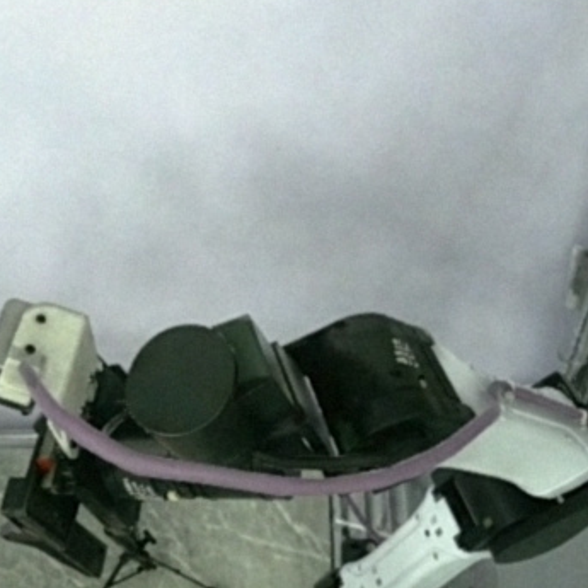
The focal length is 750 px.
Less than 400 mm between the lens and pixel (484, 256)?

No

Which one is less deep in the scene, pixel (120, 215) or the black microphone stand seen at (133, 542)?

Pixel (120, 215)

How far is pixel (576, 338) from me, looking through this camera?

859 mm

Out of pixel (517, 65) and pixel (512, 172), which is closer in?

Pixel (517, 65)

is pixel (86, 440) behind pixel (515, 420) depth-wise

No

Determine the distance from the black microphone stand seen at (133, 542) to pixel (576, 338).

548 mm

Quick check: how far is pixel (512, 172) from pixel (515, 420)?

322 mm

